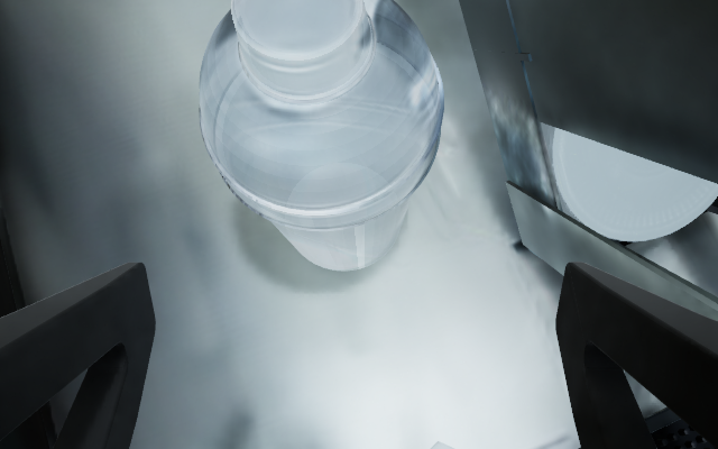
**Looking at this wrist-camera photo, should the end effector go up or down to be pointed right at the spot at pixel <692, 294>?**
down

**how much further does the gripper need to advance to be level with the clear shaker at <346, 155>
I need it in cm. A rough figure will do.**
11 centimetres

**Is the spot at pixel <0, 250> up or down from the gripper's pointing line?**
down

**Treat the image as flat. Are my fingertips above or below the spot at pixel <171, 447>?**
above

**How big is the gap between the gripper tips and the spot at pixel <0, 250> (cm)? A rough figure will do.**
31 centimetres

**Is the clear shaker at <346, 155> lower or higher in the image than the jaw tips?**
higher

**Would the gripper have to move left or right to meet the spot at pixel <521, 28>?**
right

